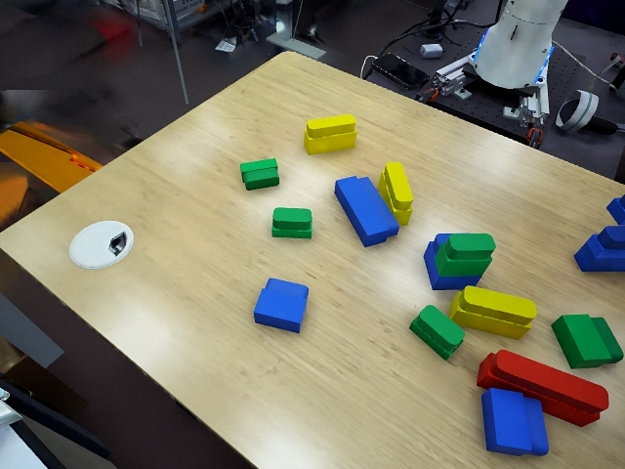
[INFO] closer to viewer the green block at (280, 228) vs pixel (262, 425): pixel (262, 425)
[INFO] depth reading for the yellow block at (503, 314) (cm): 53.0
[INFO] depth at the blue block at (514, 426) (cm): 46.6
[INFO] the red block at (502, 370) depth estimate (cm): 47.8
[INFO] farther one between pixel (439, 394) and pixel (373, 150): pixel (373, 150)
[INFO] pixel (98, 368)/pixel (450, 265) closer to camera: pixel (450, 265)
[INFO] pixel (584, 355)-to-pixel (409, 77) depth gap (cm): 51.9
